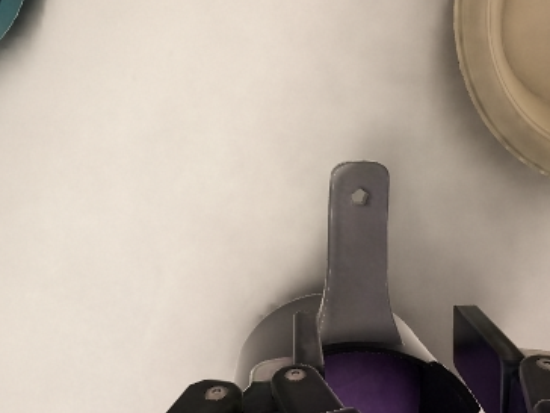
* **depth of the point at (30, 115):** 0.253 metres
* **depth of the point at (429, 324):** 0.279 metres
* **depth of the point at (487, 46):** 0.210 metres
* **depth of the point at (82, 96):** 0.250 metres
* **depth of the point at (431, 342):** 0.281 metres
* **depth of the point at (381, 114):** 0.252 metres
